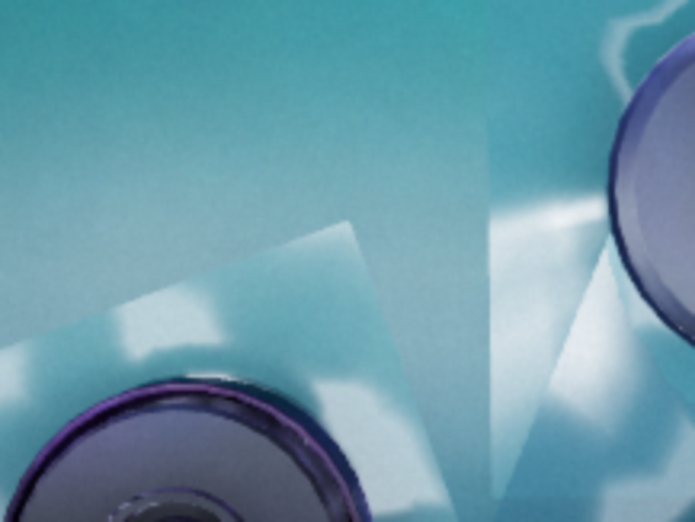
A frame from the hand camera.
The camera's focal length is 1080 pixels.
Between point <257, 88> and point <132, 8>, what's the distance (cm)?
Approximately 2.7cm.

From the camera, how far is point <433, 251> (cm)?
That's 19.3cm.

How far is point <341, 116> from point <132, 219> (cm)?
Best guess: 4.2cm.

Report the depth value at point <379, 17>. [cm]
It's roughly 19.4cm from the lens.

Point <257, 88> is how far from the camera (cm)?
About 19.8cm.

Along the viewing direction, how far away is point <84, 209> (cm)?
It's roughly 20.3cm from the lens.

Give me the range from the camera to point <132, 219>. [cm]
Somewhere near 20.2cm.

